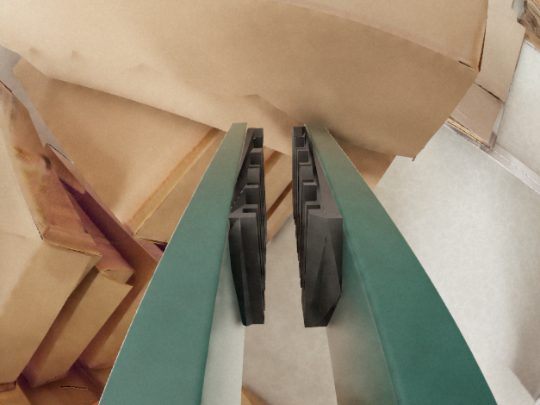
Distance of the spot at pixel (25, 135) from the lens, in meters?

0.144 m

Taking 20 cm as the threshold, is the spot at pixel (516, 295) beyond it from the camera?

yes

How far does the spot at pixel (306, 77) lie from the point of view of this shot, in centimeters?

5.6 cm

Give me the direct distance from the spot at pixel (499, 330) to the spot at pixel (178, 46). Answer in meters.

0.386 m

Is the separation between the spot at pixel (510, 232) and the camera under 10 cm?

no

